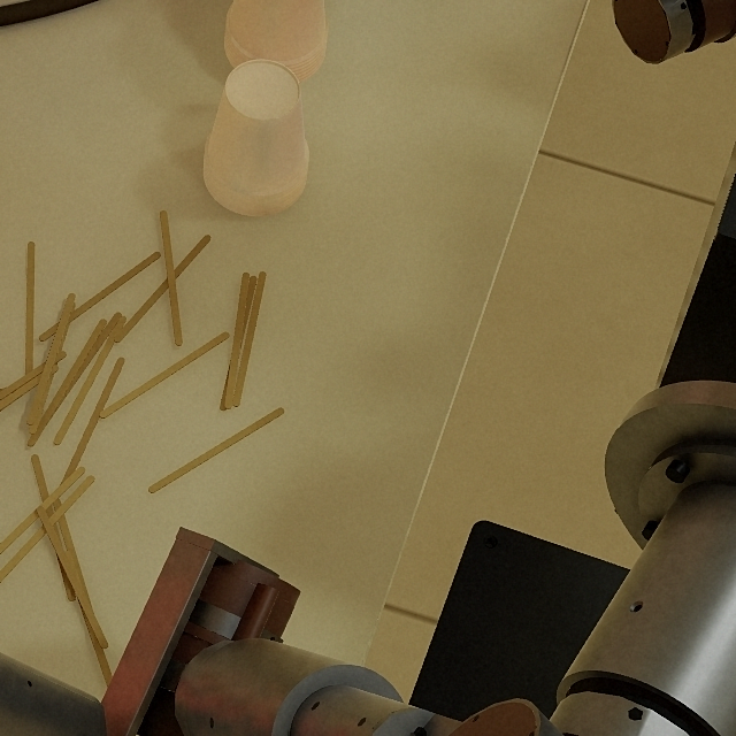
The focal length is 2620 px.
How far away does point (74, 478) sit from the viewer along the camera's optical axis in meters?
1.682

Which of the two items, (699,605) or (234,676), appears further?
(234,676)

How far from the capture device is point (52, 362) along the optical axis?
1.720 meters

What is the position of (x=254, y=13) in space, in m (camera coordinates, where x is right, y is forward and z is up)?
(-0.077, 1.782, 0.241)

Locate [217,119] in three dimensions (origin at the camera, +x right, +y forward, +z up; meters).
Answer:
(-0.101, 1.763, 0.167)

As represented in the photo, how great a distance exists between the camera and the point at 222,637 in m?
1.425

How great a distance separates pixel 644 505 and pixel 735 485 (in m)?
0.068

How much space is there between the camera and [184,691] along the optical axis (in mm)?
1374

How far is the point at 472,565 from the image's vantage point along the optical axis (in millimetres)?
2248

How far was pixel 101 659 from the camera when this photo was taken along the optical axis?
5.314ft

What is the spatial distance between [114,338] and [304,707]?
0.543 m

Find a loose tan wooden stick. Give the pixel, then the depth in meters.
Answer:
[66,315], 1.742 meters

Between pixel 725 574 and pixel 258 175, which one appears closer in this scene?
pixel 725 574

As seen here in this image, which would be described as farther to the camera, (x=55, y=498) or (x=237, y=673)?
(x=55, y=498)

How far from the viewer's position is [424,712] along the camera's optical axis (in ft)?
3.870

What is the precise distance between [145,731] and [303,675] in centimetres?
19.0

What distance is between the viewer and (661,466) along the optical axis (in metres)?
1.230

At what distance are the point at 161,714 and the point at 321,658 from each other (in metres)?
0.166
